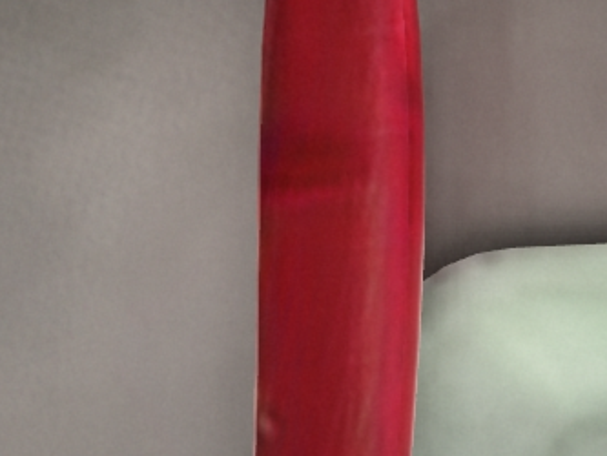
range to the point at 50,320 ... 192 mm.
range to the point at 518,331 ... 159 mm.
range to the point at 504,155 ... 177 mm.
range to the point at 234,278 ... 186 mm.
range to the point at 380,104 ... 127 mm.
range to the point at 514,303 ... 156 mm.
